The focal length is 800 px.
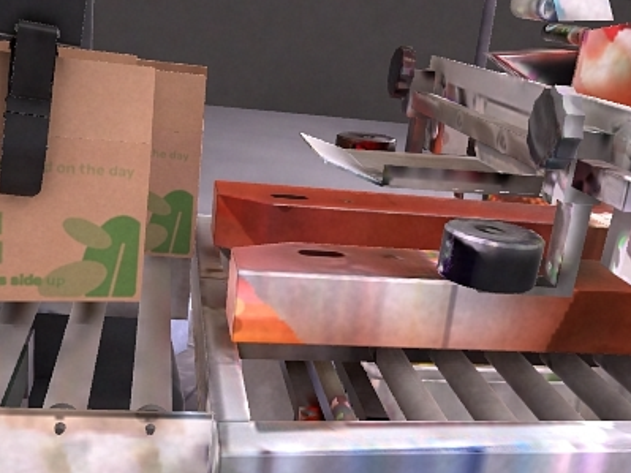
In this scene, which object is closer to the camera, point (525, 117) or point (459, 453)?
point (459, 453)

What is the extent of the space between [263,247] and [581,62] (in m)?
0.31

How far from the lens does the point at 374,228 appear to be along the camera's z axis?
78.8cm

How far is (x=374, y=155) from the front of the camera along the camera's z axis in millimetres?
748

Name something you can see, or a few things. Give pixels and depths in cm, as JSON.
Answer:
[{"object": "steel roller table", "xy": [7, 470], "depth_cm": 49.5}, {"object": "metal roller", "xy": [73, 351], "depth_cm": 56.4}]

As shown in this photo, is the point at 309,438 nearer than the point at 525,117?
Yes

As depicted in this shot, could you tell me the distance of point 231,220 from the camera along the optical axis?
0.78 meters

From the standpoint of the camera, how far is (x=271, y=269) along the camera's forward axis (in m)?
0.58

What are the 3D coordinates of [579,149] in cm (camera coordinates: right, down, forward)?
(18.0, -5.9, 54.3)

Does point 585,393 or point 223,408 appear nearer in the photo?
point 223,408

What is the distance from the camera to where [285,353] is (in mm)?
662

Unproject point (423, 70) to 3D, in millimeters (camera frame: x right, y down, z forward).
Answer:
(122, -188, 910)

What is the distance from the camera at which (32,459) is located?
1.624ft

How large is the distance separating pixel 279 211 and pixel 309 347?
0.16 meters

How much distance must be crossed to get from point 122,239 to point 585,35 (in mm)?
412

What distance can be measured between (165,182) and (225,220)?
68 mm

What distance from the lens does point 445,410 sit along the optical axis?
120.2cm

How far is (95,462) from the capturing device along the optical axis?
0.50 m
